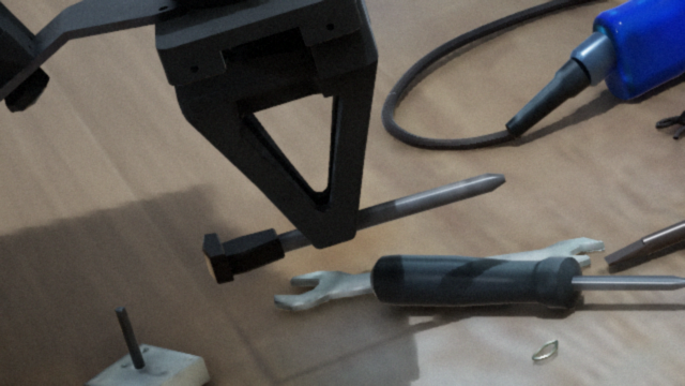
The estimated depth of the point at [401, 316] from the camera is 37.5 inches.
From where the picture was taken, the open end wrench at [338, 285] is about 38.6 inches away.
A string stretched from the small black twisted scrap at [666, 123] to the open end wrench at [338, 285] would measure 6.0 inches.
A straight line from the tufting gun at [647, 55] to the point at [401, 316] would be 7.2 inches long.
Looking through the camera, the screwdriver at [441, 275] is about 36.8 inches away.
